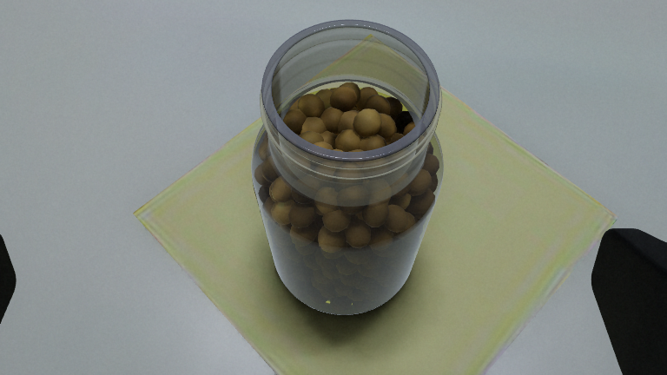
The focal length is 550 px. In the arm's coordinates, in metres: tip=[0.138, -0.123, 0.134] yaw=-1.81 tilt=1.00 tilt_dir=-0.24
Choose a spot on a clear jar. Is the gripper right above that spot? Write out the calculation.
Clear jar: pixel (360, 246)
Spot straight below the gripper: (318, 372)
Gap right in the picture ≈ 0.010 m
Gap up in the picture ≈ 0.017 m
Picture right, in the arm's axes = (cos(yaw), sin(yaw)) = (cos(-1.81), sin(-1.81)) = (-0.237, -0.972)
Picture up, in the arm's axes = (-sin(yaw), cos(yaw)) = (0.972, -0.237)
Move = gap right × picture right + gap up × picture up = 0.010 × (-0.237, -0.972) + 0.017 × (0.972, -0.237) = (0.014, -0.014) m
New position = tip + move = (0.138, -0.123) + (0.014, -0.014) = (0.152, -0.137) m
Length of the move = √(0.014² + (-0.014)²) = 0.01980 m
Lined up (within 0.02 m)? 0.01980 < 0.02, so yes
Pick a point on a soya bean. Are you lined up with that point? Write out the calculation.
Soya bean: pixel (332, 115)
Spot straight below the gripper: (318, 372)
Gap right in the picture ≈ 0.004 m
Gap up in the picture ≈ 0.047 m
Picture right, in the arm's axes = (cos(yaw), sin(yaw)) = (cos(-1.81), sin(-1.81)) = (-0.237, -0.972)
Picture up, in the arm's axes = (-sin(yaw), cos(yaw)) = (0.972, -0.237)
Move = gap right × picture right + gap up × picture up = 0.004 × (-0.237, -0.972) + 0.047 × (0.972, -0.237) = (0.045, -0.015) m
New position = tip + move = (0.138, -0.123) + (0.045, -0.015) = (0.183, -0.138) m
Length of the move = √(0.045² + (-0.015)²) = 0.047 m
Lined up (within 0.02 m)? 0.047 ≥ 0.02, so no
